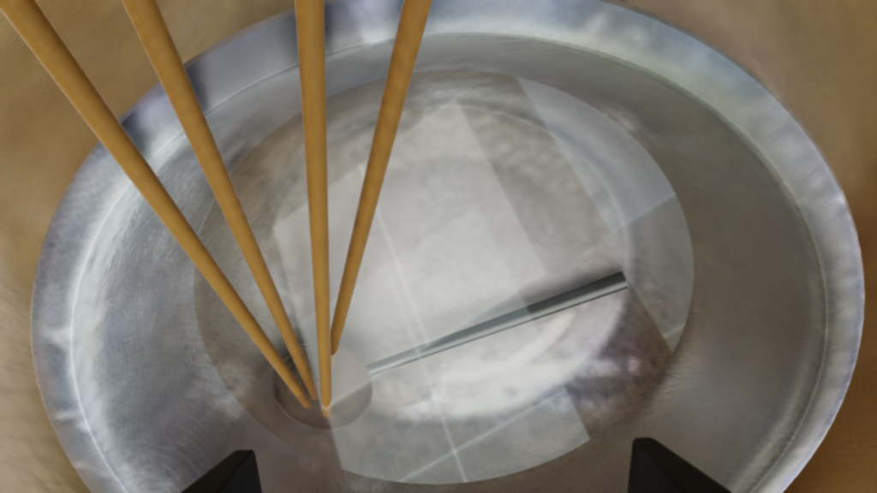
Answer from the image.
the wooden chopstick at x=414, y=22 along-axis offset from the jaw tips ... 8.1cm.
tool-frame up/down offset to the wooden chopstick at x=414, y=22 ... Up by 6.1cm.
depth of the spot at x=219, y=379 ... 28.6cm.
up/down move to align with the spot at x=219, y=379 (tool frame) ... Down by 8.9cm.
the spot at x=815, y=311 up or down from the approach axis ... Down.
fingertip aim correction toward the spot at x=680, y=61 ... Right by 6.2cm and up by 5.0cm.
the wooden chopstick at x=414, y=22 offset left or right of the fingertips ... Left by 0.6cm.
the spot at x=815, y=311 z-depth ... 22.4cm.
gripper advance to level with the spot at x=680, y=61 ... 9.4cm.
